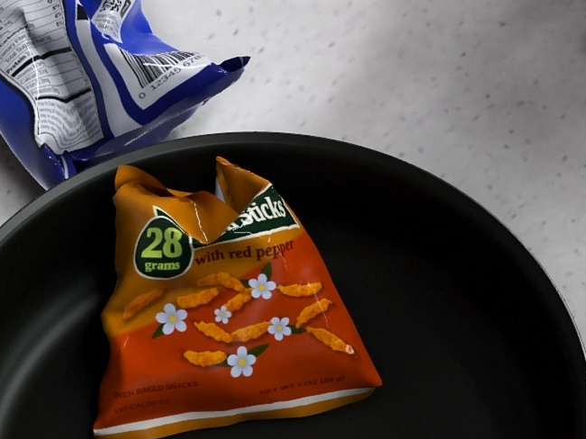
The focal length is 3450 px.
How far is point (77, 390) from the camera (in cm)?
148.1
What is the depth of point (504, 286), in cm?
146.2
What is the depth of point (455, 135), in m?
1.555
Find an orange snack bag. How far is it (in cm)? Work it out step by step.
Pixel: (233, 269)
Endpoints: (211, 193), (239, 421)
Span in pixels = √((239 - 211)² + (421 - 193)²) = 230 px
True span ≈ 9.8 cm
Distance = focal length · true span / span in pixels = 3450 · 9.8 / 230 = 147.0 cm
